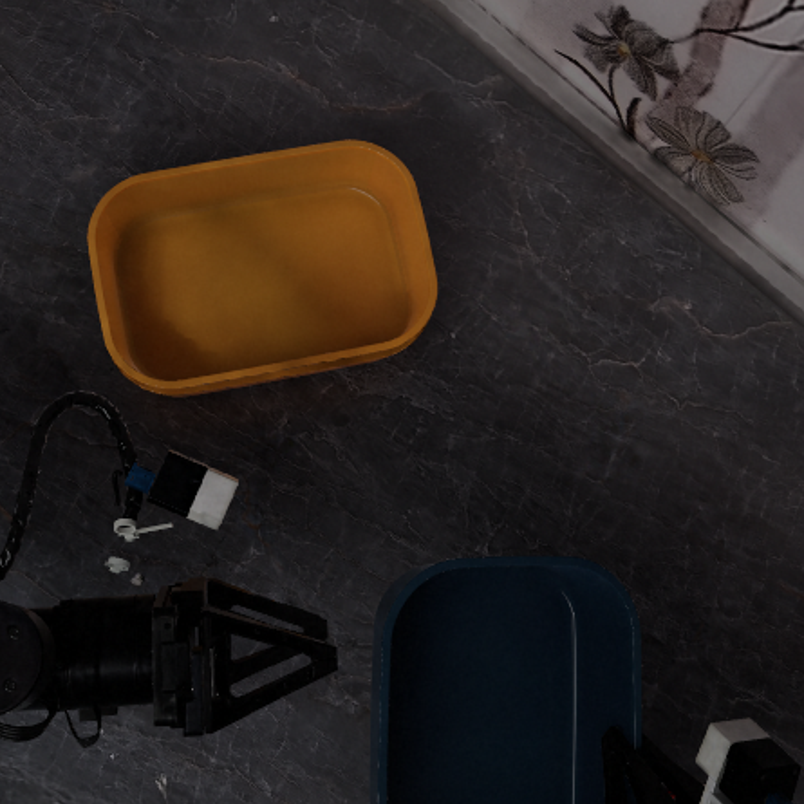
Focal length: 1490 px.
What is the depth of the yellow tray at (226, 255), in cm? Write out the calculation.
Real size: about 24.6 cm
Edges: (96, 293), (428, 232)
Apparent size = sqrt((428 - 96)^2 + (293 - 232)^2) = 338 px
Depth = focal length * real size / apparent size = 1490 * 24.6 / 338 = 108.4 cm
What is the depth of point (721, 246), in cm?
123.8
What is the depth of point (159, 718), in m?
0.814
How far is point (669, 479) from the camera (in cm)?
116.4
